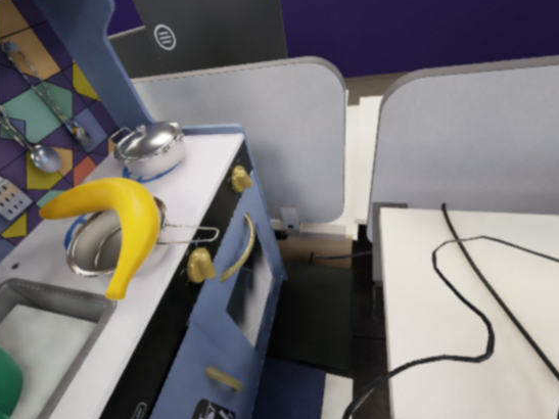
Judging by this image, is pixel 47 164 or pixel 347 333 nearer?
pixel 47 164

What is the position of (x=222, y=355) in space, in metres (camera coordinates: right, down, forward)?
(-0.081, 0.201, 0.366)

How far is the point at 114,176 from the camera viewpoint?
38.1 cm

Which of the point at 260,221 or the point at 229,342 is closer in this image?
the point at 229,342

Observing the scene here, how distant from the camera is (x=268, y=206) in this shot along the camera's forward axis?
26.95 inches

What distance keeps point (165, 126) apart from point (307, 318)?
1.756 feet

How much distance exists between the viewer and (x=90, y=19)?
1.051 feet

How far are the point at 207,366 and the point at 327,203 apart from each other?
0.42 m

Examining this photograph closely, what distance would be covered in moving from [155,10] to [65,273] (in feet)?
1.97

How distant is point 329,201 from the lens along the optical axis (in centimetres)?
62.4

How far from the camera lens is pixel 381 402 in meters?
1.11

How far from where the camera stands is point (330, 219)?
0.67 meters

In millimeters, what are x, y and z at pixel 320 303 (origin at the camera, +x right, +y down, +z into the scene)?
(101, 237, 684)

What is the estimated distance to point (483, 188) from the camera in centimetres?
45.8

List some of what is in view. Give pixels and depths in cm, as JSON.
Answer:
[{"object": "oven door", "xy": [240, 263], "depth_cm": 36.8}, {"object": "cabinet door", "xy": [190, 415], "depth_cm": 29.7}, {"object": "ripe banana", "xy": [131, 206], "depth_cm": 22.6}, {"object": "silver pot lid", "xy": [149, 145], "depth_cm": 34.6}]

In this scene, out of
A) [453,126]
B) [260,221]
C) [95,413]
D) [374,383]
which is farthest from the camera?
[260,221]

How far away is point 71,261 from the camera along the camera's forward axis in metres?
0.24

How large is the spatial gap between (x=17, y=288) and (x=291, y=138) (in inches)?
17.63
